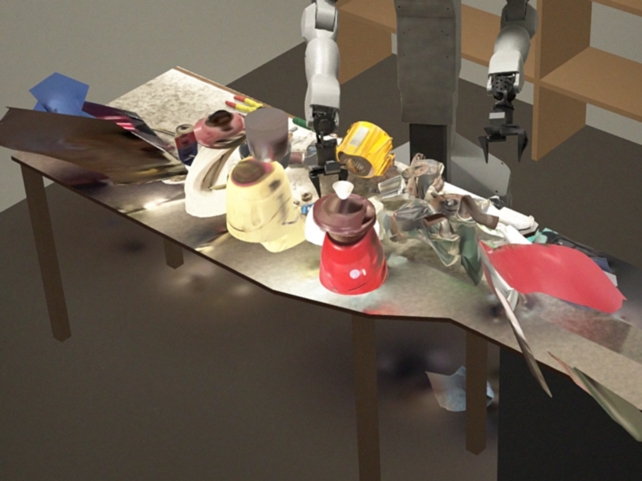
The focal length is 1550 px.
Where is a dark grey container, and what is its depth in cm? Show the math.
Location: (268, 146)
Edge pixels: (265, 107), (267, 162)
Size in pixels = √((267 − 265)² + (162 − 107)²) = 55 px
Physical size ≈ 15.5 cm
Depth = focal length × physical size ÷ size in pixels = 1550 × 15.5 ÷ 55 = 436.8 cm
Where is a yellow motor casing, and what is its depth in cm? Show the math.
Location: (370, 153)
Edge pixels: (350, 126), (381, 175)
Size in pixels = √((381 − 350)² + (175 − 126)²) = 58 px
Physical size ≈ 17.5 cm
Depth = focal length × physical size ÷ size in pixels = 1550 × 17.5 ÷ 58 = 467.7 cm
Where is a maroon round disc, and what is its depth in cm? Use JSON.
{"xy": [344, 208], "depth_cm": 402.0}
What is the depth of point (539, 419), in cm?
417.8
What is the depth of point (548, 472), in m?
4.24
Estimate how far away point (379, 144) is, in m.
4.63
